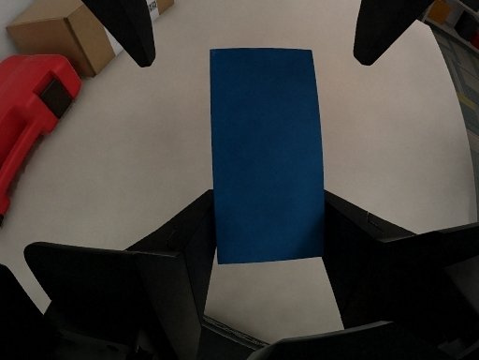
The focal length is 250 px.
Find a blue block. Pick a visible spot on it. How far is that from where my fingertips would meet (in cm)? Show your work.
Where the fingertips would meet: pixel (263, 201), depth ≈ 11.0 cm
Blue block: pixel (272, 223), depth ≈ 8.5 cm
Forward = object depth − fingertip depth = 8.5 − 11.0 = -2.5 cm
Right of the fingertips ≈ 0.1 cm
Down from the fingertips ≈ 0.6 cm
Total distance = √(forward² + right² + down²) = √((-2.5)² + 0.1² + 0.6²) = 2.6 cm
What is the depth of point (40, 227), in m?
0.210
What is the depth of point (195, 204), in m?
0.087
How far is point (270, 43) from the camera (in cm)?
32.5
